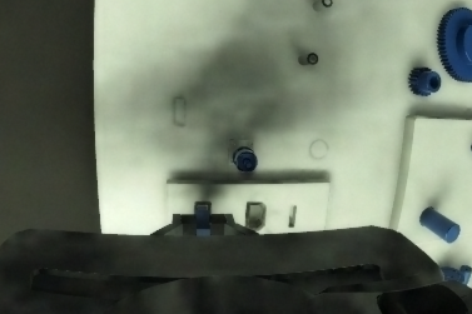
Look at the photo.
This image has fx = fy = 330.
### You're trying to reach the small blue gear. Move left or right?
Right

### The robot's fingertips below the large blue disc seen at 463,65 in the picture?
Yes

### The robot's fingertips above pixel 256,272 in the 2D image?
Yes

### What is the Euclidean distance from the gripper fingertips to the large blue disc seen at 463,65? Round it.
10 inches

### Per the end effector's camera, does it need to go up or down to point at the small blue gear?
Up

